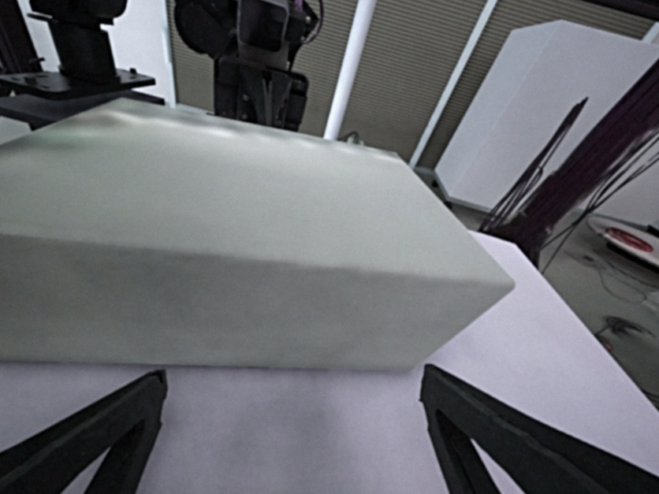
Prompt: What distance is the grey-green box at [176, 210] from the camera at?
Response: 3.4 inches

Prompt: What distance is point [63, 362] from the camera at?
Response: 4.2 inches

Prompt: What distance is point [125, 481] from the camera at?
Response: 2.5 inches

Prompt: What distance is point [347, 312] from the camera at?
Response: 4.3 inches

